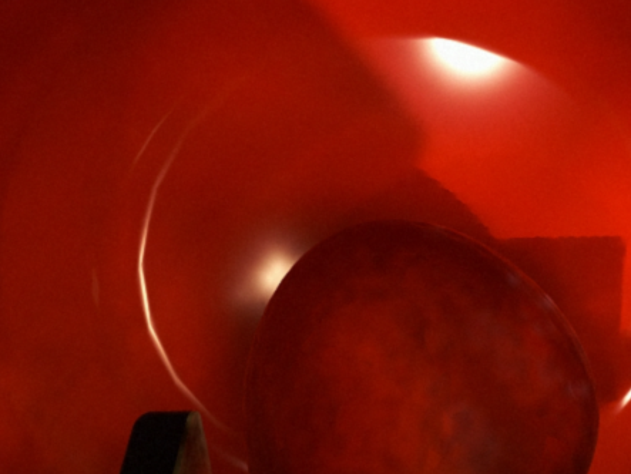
Quick one: the round red fruit seen at [371, 357] or the spot at pixel [228, 457], which is farther out from the camera?
(a) the spot at pixel [228, 457] (b) the round red fruit seen at [371, 357]
a
How far is the spot at pixel [406, 234] from me, looking through this camera?
(a) 3.5 in (b) 6.3 in
a
Please tell me the depth of the spot at pixel [94, 81] as seen from the camera.
(a) 29.9 in (b) 7.4 in (c) 3.6 in (d) 14.8 in
c
From the camera, how far is the spot at pixel [331, 104]?
(a) 4.1 in (b) 0.4 in (c) 1.9 in (d) 0.9 in
a
what depth is the spot at pixel [44, 60] at
(a) 5.4 in (b) 3.4 in
b
what's the real distance the round red fruit seen at [371, 357] to the spot at pixel [44, 60]
(a) 0.9 in (b) 0.4 in (c) 4.0 in (d) 1.9 in
d
